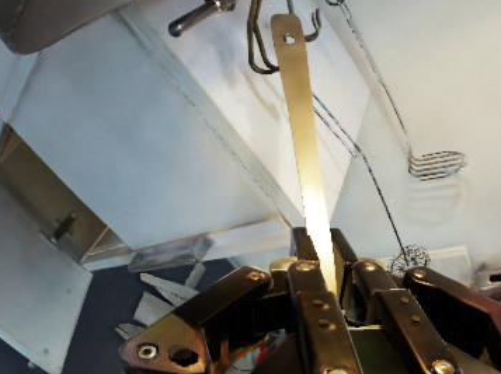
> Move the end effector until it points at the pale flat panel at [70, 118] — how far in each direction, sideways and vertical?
Left by 23.0 cm / up by 5.0 cm.
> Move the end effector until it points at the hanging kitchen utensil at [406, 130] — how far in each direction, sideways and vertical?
Right by 18.6 cm / up by 2.8 cm.
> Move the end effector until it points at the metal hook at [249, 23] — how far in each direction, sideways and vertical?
Left by 3.0 cm / up by 11.9 cm.
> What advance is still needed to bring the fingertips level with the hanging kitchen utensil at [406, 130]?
30.5 cm.
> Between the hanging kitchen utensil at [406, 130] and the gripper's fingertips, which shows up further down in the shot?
The gripper's fingertips.
